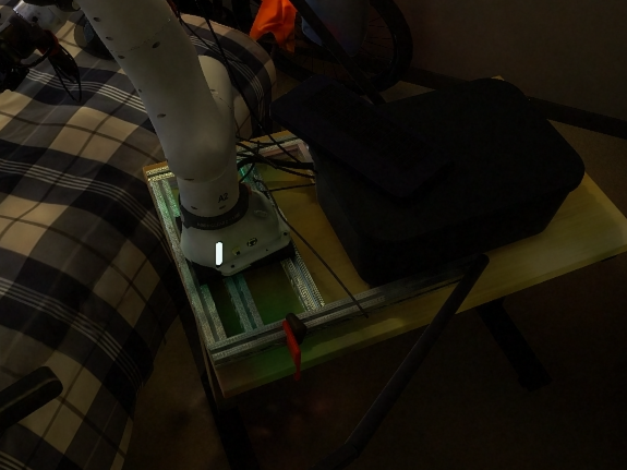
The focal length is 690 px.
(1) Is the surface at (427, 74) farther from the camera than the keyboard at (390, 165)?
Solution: Yes.
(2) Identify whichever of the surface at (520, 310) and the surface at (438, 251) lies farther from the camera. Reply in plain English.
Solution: The more distant is the surface at (520, 310).
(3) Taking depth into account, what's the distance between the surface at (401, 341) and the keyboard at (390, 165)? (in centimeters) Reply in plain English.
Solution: About 95 cm.
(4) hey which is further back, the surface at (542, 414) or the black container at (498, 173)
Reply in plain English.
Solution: That would be the surface at (542, 414).
